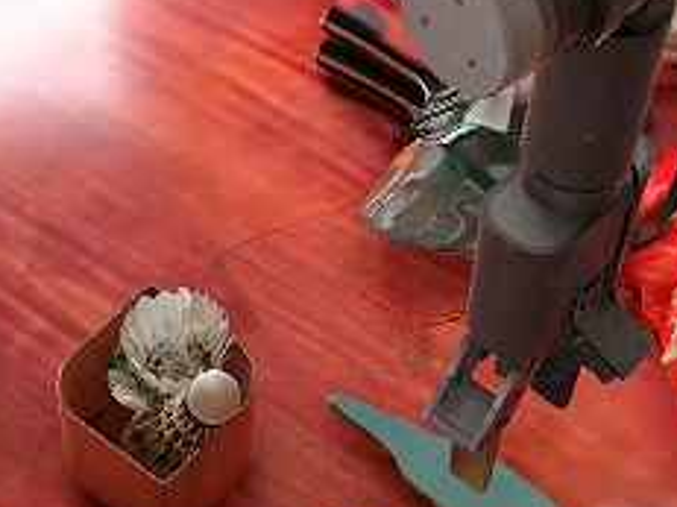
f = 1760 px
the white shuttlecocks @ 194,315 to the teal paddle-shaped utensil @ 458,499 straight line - 175 mm
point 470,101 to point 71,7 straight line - 304 mm
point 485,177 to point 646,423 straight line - 174 mm
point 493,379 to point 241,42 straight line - 318 mm
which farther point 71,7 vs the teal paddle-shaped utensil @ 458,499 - Point 71,7
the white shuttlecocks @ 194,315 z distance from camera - 969 mm
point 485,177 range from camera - 1069 mm
